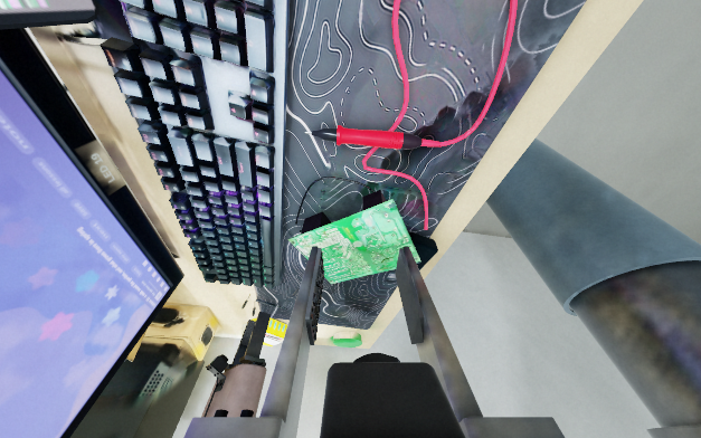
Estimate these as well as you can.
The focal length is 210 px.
Prompt: Can you tell how much farther the camera is from the green disc at column 344, row 342 than from the cardboard box at column 179, row 317? In centimeters, please.
Response: 12.2cm

Prompt: If you measured from the camera, how much farther would pixel column 451, row 81 be than the keyboard at column 212, row 41? In centimeters, please.
Response: 3.8cm

Prompt: Quick one: depth of the red probe at column 389, row 142? In centimeters, please.
Response: 21.5cm

Prompt: camera to pixel column 2, row 264 distance pls
In centimeters, please.
Response: 15.2cm

Prompt: how far is it the green disc at column 344, row 342 to the red probe at column 389, row 142
In centimeters, please.
Response: 62.2cm

Prompt: Based on this photo, what's the distance between the cardboard box at column 179, row 317 and pixel column 86, row 184? In centimeters, please.
Response: 45.7cm

Prompt: Which is more close to camera, pixel column 133, row 289 or pixel column 245, row 346?
Response: Pixel column 133, row 289

Prompt: camera to pixel column 86, row 184 distance pls
In centimeters, please.
Response: 19.6cm

